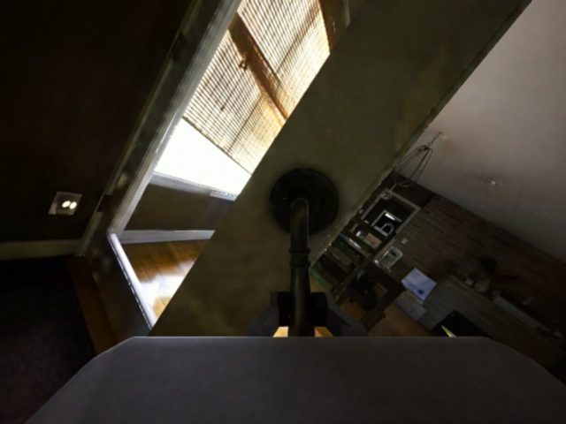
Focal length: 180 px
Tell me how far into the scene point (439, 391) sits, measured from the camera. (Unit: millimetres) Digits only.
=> 67
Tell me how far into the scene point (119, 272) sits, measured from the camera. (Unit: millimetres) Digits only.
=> 722
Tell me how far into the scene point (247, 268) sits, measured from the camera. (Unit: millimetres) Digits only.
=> 197
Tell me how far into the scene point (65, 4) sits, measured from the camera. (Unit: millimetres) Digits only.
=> 494
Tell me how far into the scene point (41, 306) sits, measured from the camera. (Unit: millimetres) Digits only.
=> 678
